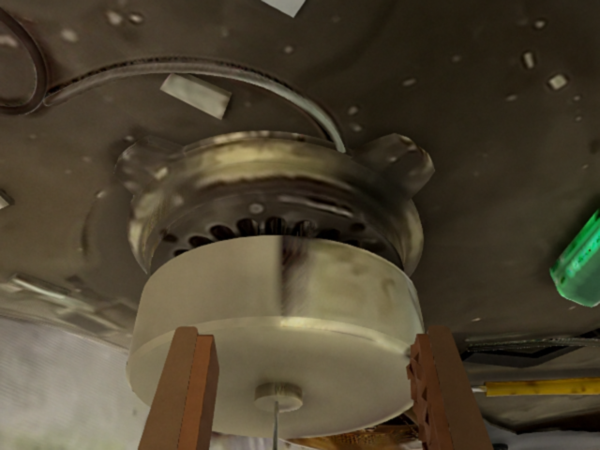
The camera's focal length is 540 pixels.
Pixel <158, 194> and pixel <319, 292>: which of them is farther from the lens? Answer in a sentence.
My answer is pixel <158, 194>.
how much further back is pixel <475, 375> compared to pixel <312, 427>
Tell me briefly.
Looks like 11.2 cm.
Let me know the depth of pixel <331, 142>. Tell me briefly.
Estimated at 18.1 cm.
